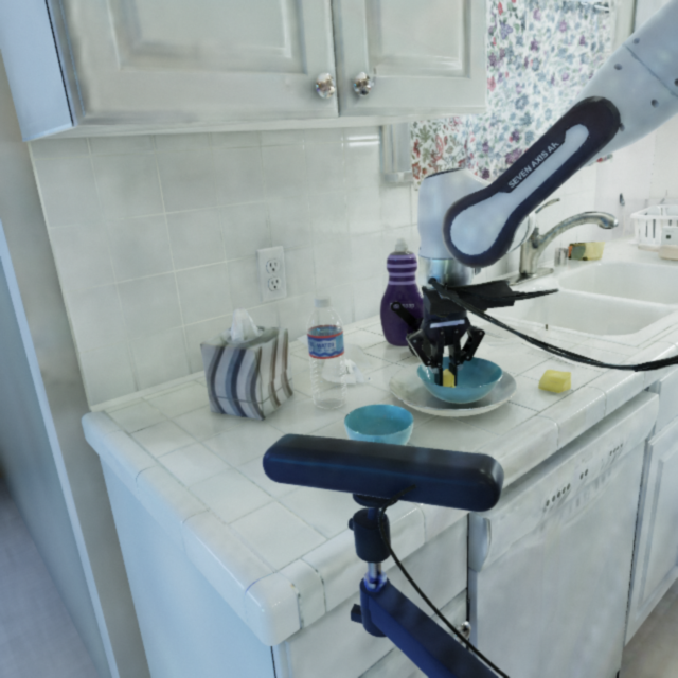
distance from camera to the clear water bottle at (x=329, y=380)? about 37.3 in
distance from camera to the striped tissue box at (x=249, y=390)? about 36.8 in
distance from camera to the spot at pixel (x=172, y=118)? about 27.7 in
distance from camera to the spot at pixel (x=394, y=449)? about 15.6 in
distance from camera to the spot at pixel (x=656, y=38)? about 24.7 in
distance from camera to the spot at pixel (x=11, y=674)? about 61.7 in
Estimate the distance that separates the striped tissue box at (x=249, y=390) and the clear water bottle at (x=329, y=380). about 5.4 in
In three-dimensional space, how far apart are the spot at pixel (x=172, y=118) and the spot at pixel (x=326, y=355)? about 16.9 in
